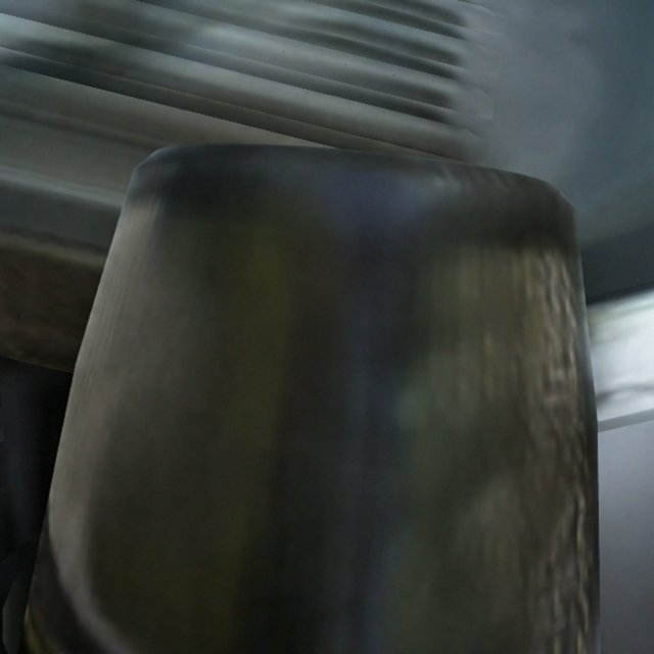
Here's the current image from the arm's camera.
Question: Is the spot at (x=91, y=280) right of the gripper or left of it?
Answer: From what I can see, left.

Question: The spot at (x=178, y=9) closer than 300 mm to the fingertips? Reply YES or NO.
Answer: YES.

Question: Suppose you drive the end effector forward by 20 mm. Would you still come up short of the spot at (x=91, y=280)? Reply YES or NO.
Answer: YES.

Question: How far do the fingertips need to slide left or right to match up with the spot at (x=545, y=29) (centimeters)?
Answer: For the spot at (x=545, y=29): 4.7 cm right.

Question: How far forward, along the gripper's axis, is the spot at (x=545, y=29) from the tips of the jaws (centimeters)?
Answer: 13.0 cm in the pointing direction.

